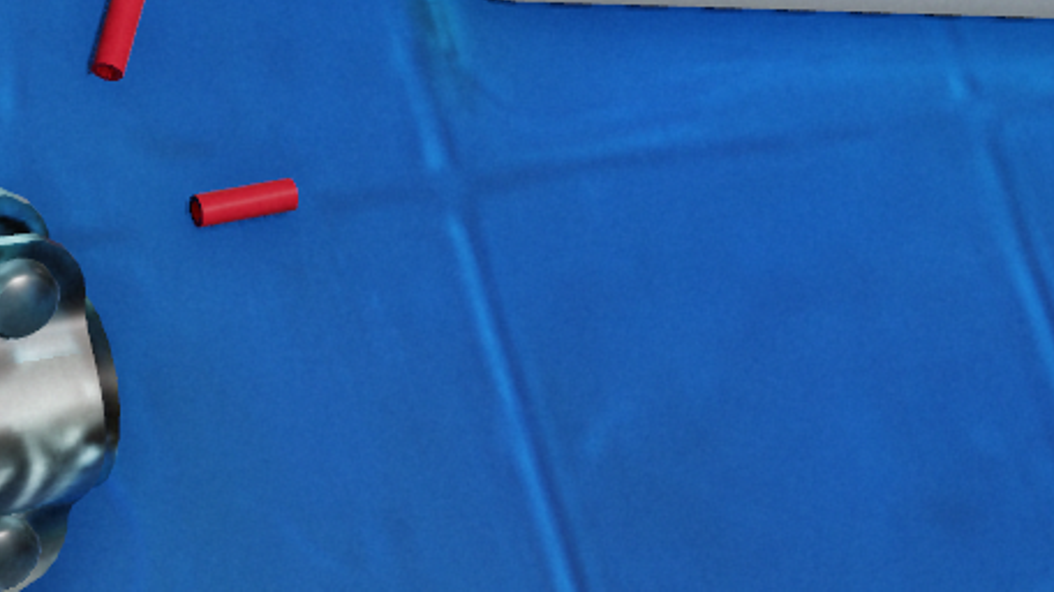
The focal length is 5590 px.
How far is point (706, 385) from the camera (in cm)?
52.4
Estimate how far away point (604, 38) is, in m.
0.537
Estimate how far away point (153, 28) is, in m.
0.519
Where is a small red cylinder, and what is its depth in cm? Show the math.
Position in the image: (257, 195)
Endpoints: (189, 212), (297, 193)
Span in pixels = √((297 − 189)² + (212 − 193)²) = 110 px
True span ≈ 1.0 cm
Distance from the camera = focal length × true span ÷ span in pixels = 5590 × 1.0 ÷ 110 = 50.8 cm
